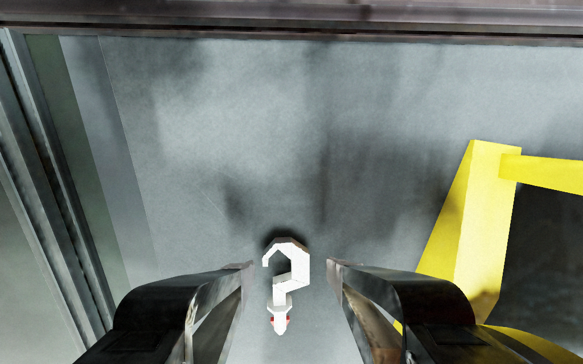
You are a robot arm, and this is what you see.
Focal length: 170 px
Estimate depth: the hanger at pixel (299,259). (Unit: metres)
0.132 metres or so.
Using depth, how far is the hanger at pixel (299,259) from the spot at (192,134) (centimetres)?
Just about 11.8 centimetres.
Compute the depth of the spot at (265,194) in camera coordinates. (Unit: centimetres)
12.8 centimetres or so.
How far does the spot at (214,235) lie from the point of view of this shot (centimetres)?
About 13.7 centimetres from the camera.
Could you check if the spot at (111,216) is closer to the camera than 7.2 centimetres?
No
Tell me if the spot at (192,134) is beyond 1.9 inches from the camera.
Yes
